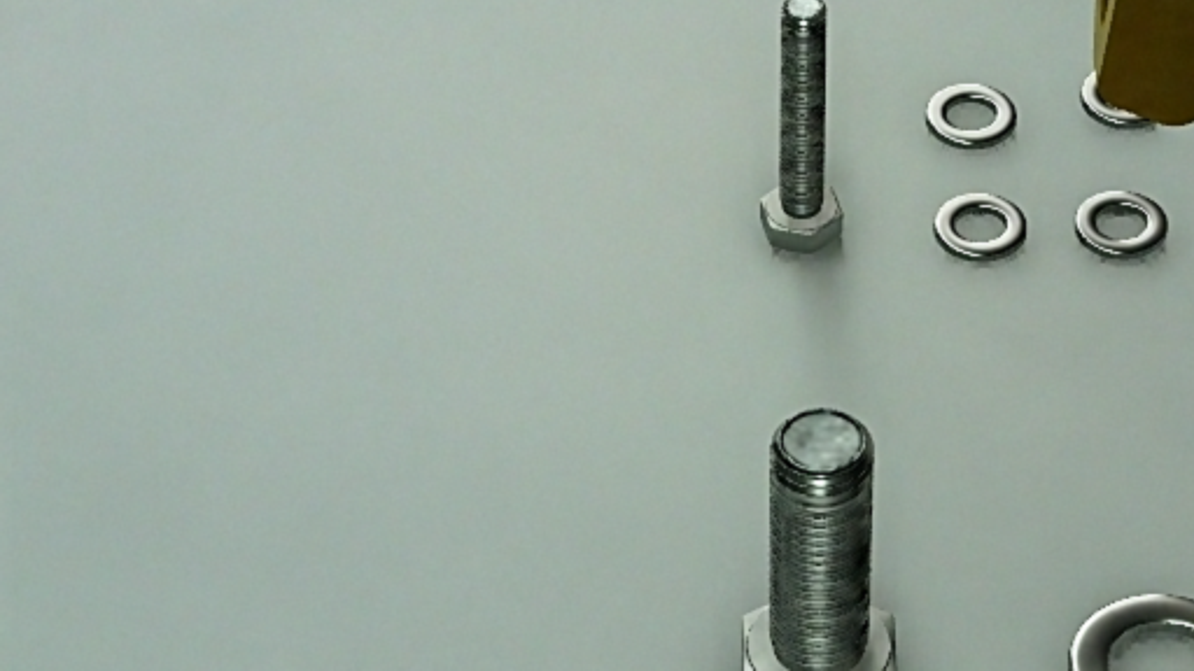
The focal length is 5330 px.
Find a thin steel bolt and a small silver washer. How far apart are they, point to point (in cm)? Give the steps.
Thin steel bolt: pixel (791, 208), depth ≈ 112.5 cm
Small silver washer: pixel (1150, 243), depth ≈ 112.8 cm
Difference in the image plane ≈ 7.6 cm
Depth difference = 112.8 - 112.5 = 0.3 cm
Total distance = √(difference in the image plane² + depth difference²) = √(7.6² + 0.3²) = 7.6 cm
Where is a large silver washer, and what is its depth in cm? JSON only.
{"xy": [1185, 623], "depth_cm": 104.5}
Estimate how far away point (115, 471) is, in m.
1.081
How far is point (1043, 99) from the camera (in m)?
1.166
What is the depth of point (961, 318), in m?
1.115
